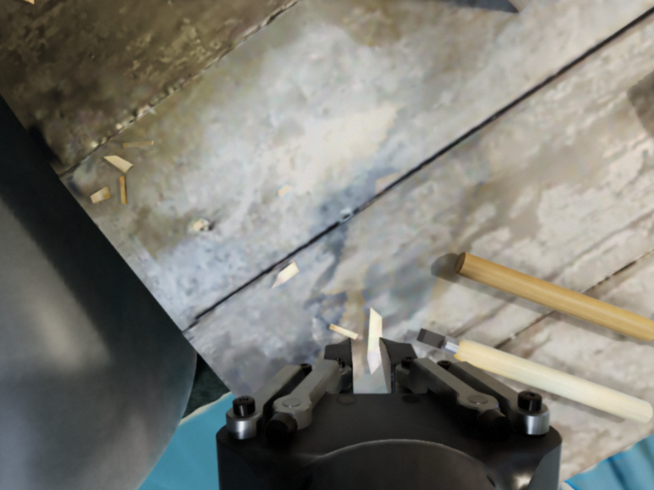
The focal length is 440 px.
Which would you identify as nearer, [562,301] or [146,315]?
[562,301]

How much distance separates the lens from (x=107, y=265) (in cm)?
32.3

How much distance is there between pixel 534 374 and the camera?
0.726 ft

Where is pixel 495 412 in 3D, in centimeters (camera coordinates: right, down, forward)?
(4.4, 4.4, 11.3)

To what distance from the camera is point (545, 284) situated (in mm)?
218

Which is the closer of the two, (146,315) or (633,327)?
(633,327)

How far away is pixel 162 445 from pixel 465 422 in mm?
349

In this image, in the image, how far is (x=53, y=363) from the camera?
274 millimetres

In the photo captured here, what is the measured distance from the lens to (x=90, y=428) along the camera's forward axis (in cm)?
28.7

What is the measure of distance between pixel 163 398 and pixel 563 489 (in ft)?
1.612

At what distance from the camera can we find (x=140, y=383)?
0.323 meters

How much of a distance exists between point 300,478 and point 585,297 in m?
0.185

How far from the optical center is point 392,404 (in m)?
0.133

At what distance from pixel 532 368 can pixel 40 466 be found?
29.8 centimetres

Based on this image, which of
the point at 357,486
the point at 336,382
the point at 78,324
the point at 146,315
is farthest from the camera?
the point at 146,315

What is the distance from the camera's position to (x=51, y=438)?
273 millimetres

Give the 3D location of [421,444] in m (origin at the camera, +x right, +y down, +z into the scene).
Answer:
(0.020, 0.041, 0.089)
